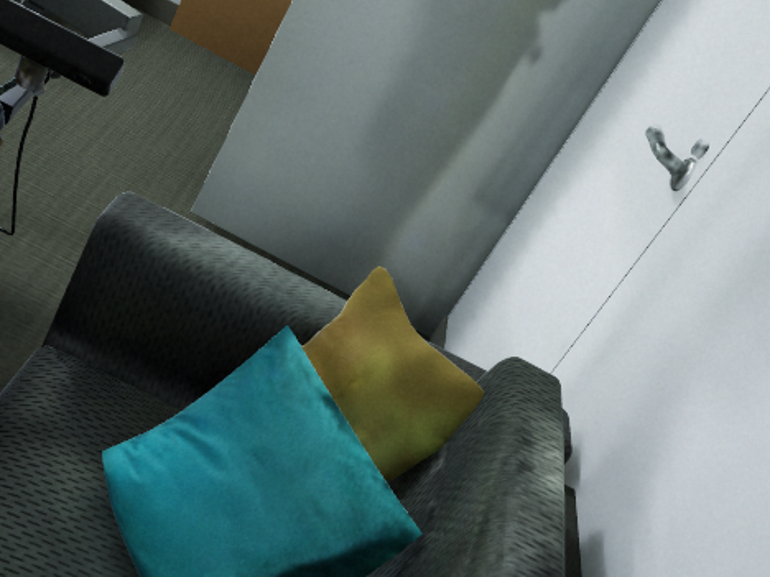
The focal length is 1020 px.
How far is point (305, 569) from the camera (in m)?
1.149
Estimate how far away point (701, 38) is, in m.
1.953
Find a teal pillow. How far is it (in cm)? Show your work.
Position in the image: (280, 444)
Endpoints: (138, 572), (355, 432)
Size in the image = √((355 - 138)² + (572 - 432)²) = 258 px
True size ≈ 29.9 cm
Depth = focal length × true size / size in the image = 1020 × 29.9 / 258 = 118.2 cm
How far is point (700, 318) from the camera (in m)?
1.371
